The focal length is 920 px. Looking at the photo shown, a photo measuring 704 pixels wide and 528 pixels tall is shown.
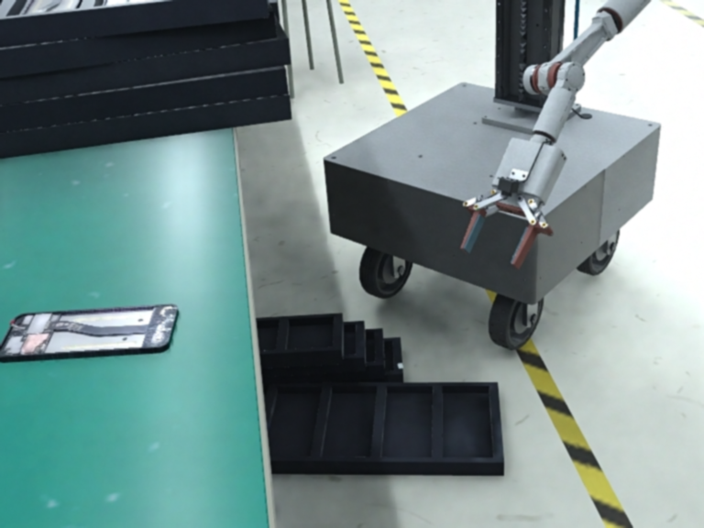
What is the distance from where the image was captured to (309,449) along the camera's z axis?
1.82 m

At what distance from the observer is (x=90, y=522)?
27.71 inches

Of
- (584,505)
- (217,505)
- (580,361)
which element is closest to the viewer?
(217,505)

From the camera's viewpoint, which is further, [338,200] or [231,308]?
[338,200]

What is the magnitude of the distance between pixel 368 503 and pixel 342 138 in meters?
1.70

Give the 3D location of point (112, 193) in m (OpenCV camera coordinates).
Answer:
(-0.311, -0.091, 1.195)

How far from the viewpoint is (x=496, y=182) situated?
1391mm

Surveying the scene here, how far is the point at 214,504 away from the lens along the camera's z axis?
2.329 feet

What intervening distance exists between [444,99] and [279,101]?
1.07m

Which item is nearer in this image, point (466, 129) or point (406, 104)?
point (466, 129)

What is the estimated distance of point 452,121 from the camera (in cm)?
222.1

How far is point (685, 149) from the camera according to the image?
9.511ft

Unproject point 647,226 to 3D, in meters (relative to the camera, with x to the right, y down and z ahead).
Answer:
(0.805, -0.101, 2.507)

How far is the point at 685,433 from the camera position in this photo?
1812mm

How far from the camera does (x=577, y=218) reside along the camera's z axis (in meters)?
1.91

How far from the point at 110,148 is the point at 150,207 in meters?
0.22

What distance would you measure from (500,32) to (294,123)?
1.34m
